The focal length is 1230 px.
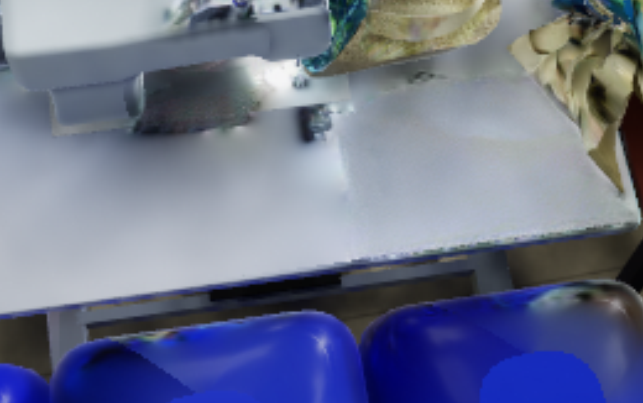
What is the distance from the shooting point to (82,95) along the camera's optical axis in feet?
6.769

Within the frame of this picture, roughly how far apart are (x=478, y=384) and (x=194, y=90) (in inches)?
28.28

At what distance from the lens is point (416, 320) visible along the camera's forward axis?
200.2cm

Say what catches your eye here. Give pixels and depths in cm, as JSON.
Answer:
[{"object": "white sewing machine", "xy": [119, 58], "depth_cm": 197.0}]

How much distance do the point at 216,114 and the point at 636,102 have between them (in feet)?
2.457

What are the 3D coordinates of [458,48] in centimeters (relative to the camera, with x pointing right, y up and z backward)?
(23.8, 26.4, -213.5)

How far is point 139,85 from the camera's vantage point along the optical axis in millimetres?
2111

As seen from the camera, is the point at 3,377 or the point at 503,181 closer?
the point at 3,377

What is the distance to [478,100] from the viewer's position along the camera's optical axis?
217.1 centimetres

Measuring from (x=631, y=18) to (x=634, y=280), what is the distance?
533 millimetres

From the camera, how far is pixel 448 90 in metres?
2.178

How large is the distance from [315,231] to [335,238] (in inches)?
1.41

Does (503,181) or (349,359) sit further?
(503,181)

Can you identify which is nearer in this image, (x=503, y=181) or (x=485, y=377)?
(x=485, y=377)

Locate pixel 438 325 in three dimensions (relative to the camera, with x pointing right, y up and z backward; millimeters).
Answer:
(191, -201, -1980)

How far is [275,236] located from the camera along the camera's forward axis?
6.775 ft

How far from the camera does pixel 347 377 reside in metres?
1.936

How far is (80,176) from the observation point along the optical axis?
2.105 metres
